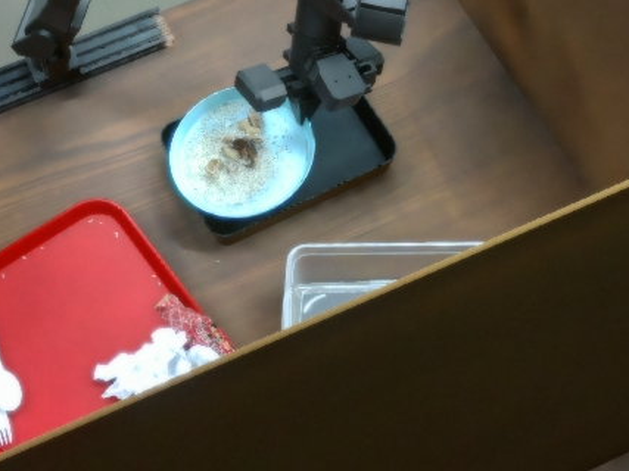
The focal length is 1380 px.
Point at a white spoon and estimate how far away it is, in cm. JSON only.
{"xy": [6, 393], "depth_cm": 166.5}
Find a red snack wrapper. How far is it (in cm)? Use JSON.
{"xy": [177, 321], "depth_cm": 169.4}
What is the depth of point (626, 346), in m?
1.199
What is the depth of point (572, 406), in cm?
129.6
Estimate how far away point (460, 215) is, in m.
1.768
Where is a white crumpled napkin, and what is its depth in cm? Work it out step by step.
Position in the image: (165, 348)
Opposite edges: (109, 387), (185, 341)
Apparent size = sqrt((185 - 109)^2 + (387 - 341)^2) = 89 px
Real size: about 10.6 cm
Depth = focal length * real size / apparent size = 1380 * 10.6 / 89 = 164.4 cm
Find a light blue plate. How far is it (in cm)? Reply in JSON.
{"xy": [184, 131], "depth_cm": 177.1}
